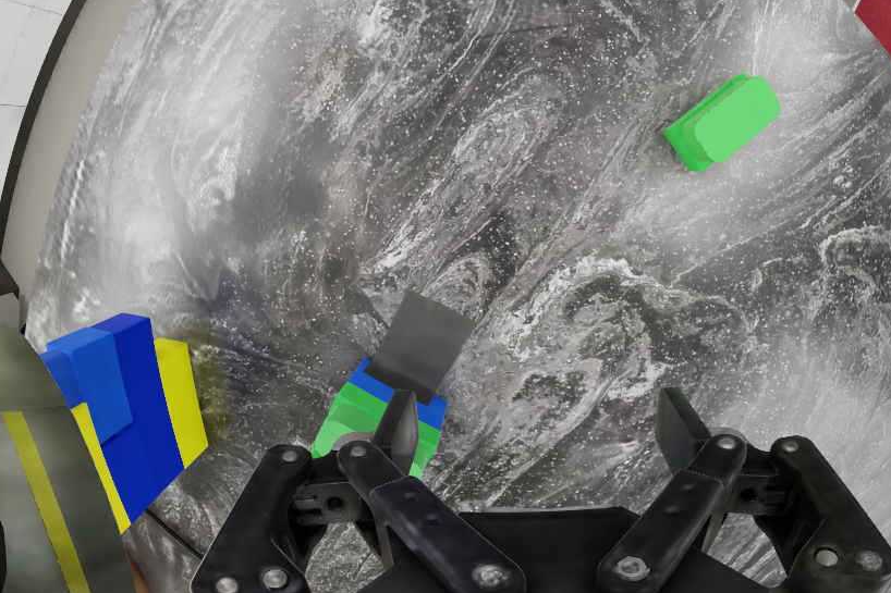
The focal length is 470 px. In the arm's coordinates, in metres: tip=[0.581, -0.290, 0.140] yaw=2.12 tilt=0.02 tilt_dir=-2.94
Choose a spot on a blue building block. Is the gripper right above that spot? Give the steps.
Blue building block: at (95, 382)
Where the gripper would land: (526, 306)
Gap right in the image ≈ -0.260 m
Gap up in the image ≈ -0.030 m
Image right, in the arm's axes = (cos(yaw), sin(yaw)) = (cos(2.12), sin(2.12)) = (-0.522, 0.853)
Image up, in the arm's axes = (-sin(yaw), cos(yaw)) = (-0.853, -0.522)
Move = gap right × image right + gap up × image up = -0.260 × (-0.522, 0.853) + (-0.030) × (-0.853, -0.522) = (0.161, -0.206) m
Target = tip + move = (0.581, -0.290) + (0.161, -0.206) = (0.742, -0.496) m
Distance to move = √(0.161² + (-0.206)²) = 0.261 m
Lined up (within 0.02 m)? 0.261 ≥ 0.02, so no
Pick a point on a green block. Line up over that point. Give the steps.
Green block: at (740, 116)
Where the gripper would land: (526, 306)
Gap right in the image ≈ 0.119 m
Gap up in the image ≈ 0.117 m
Image right, in the arm's axes = (cos(yaw), sin(yaw)) = (cos(2.12), sin(2.12)) = (-0.522, 0.853)
Image up, in the arm's axes = (-sin(yaw), cos(yaw)) = (-0.853, -0.522)
Move = gap right × image right + gap up × image up = 0.119 × (-0.522, 0.853) + 0.117 × (-0.853, -0.522) = (-0.162, 0.040) m
Target = tip + move = (0.581, -0.290) + (-0.162, 0.040) = (0.419, -0.250) m
Distance to move = √((-0.162)² + 0.040²) = 0.167 m
Lined up already (within 0.02 m)? 0.167 ≥ 0.02, so no
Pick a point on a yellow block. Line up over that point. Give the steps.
Yellow block: at (187, 425)
Where the gripper would land: (526, 306)
Gap right in the image ≈ -0.263 m
Gap up in the image ≈ -0.102 m
Image right, in the arm's axes = (cos(yaw), sin(yaw)) = (cos(2.12), sin(2.12)) = (-0.522, 0.853)
Image up, in the arm's axes = (-sin(yaw), cos(yaw)) = (-0.853, -0.522)
Move = gap right × image right + gap up × image up = -0.263 × (-0.522, 0.853) + (-0.102) × (-0.853, -0.522) = (0.224, -0.171) m
Target = tip + move = (0.581, -0.290) + (0.224, -0.171) = (0.805, -0.461) m
Distance to move = √(0.224² + (-0.171)²) = 0.282 m
Lined up already (within 0.02 m)? 0.282 ≥ 0.02, so no
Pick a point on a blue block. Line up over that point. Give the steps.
Blue block: at (134, 471)
Where the gripper would land: (526, 306)
Gap right in the image ≈ -0.262 m
Gap up in the image ≈ -0.100 m
Image right, in the arm's axes = (cos(yaw), sin(yaw)) = (cos(2.12), sin(2.12)) = (-0.522, 0.853)
Image up, in the arm's axes = (-sin(yaw), cos(yaw)) = (-0.853, -0.522)
Move = gap right × image right + gap up × image up = -0.262 × (-0.522, 0.853) + (-0.100) × (-0.853, -0.522) = (0.222, -0.171) m
Target = tip + move = (0.581, -0.290) + (0.222, -0.171) = (0.803, -0.461) m
Distance to move = √(0.222² + (-0.171)²) = 0.280 m
Lined up already (within 0.02 m)? 0.280 ≥ 0.02, so no
